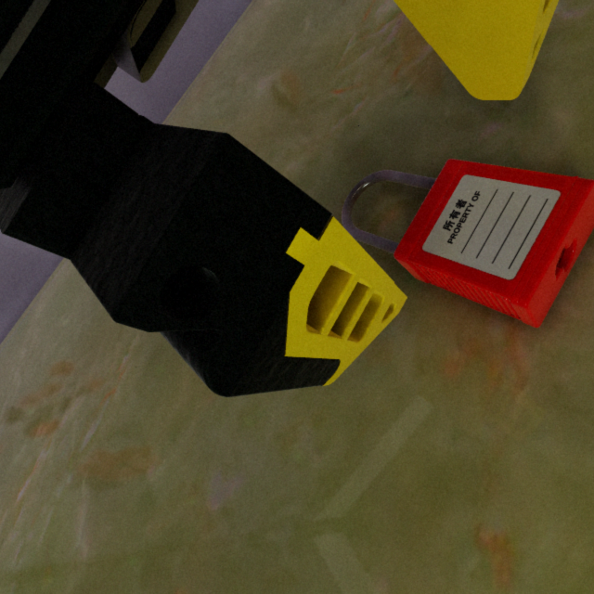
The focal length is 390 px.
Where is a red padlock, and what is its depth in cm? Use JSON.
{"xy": [464, 251], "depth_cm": 11.2}
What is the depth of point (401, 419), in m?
0.125
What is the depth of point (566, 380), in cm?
10.4
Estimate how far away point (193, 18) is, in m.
0.350
